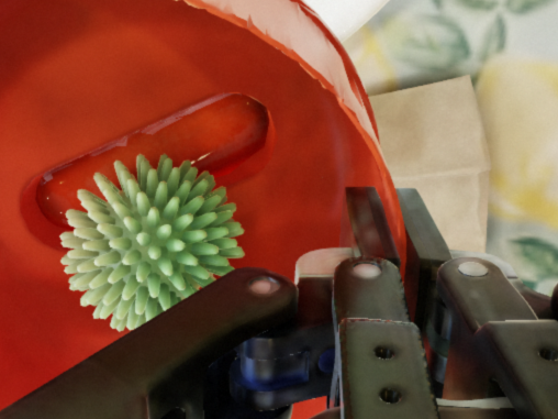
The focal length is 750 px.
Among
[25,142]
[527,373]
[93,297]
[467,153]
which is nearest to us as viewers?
[527,373]

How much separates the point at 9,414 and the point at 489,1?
280 mm

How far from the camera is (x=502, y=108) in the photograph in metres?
0.337

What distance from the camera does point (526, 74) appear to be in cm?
33.1

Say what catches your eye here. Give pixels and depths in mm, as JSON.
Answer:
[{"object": "green spiky ball", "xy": [156, 233], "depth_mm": 169}]

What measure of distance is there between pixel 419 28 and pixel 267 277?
0.223 m

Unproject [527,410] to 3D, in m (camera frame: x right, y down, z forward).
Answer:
(0.031, 0.025, 0.095)

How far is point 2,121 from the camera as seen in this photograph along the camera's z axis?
189 mm

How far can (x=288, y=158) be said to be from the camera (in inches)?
7.75

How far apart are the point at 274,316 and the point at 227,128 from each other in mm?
95

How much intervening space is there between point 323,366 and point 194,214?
0.195 feet

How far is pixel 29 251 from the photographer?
20.6cm

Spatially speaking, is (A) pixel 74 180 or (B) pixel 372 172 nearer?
(B) pixel 372 172

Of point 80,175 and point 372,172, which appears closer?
point 372,172

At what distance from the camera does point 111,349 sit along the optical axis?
107mm

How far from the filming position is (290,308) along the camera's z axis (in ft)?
0.401

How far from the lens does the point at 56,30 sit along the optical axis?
0.180 metres

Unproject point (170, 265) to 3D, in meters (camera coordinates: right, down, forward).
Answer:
(-0.024, 0.012, 0.166)
